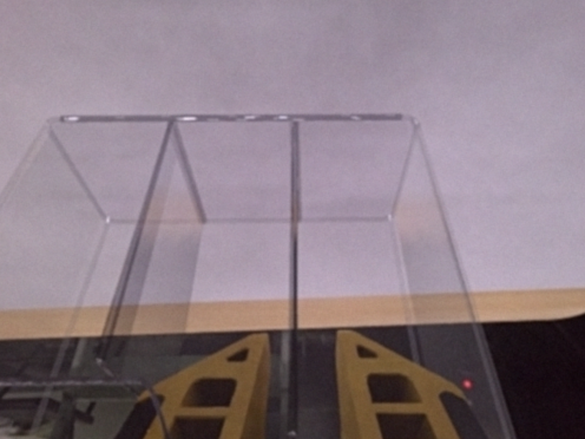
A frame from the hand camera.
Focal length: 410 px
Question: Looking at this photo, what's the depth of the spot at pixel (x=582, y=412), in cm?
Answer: 109.6 centimeters

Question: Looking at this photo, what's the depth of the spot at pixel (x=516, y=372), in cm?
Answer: 115.9 centimeters

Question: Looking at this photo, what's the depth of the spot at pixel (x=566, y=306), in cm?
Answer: 30.5 centimeters

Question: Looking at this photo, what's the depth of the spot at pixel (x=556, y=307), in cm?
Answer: 30.7 centimeters

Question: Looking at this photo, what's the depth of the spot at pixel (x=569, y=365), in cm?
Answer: 116.8 centimeters

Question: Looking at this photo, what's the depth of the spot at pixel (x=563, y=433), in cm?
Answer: 107.2 centimeters

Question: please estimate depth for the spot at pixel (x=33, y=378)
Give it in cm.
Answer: 8.6 centimeters

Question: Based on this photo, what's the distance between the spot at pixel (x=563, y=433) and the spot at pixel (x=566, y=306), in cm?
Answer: 104.7 centimeters

